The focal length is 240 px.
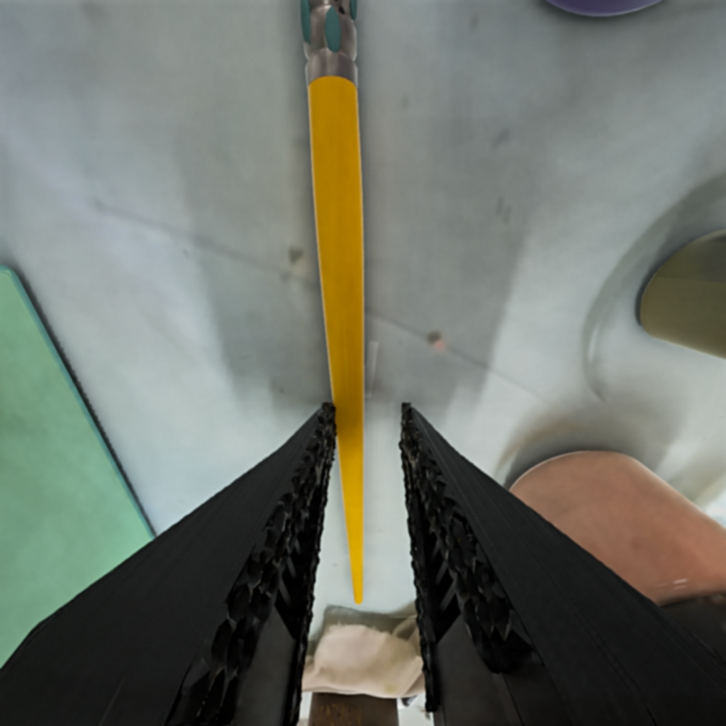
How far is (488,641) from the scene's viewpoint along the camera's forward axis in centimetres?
3.2

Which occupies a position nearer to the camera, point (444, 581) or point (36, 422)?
point (444, 581)

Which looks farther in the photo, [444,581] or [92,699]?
[444,581]

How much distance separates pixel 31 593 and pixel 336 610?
16.9cm

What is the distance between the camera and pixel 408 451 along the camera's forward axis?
82 mm

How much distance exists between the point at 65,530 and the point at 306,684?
0.24 metres

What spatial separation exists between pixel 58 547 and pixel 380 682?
21.1cm

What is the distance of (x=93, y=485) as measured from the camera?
0.11 metres

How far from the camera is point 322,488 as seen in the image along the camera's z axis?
7.8cm

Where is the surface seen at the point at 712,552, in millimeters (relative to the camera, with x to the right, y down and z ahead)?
(105, 57, 73)

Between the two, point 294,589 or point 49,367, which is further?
point 49,367

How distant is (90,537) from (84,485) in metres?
0.03

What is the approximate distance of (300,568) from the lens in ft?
0.22

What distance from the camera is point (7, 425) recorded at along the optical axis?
8.2 cm

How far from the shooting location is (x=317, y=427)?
7.3 cm

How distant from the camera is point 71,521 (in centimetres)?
10.2

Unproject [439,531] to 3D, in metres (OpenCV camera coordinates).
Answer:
(0.016, 0.035, 0.050)
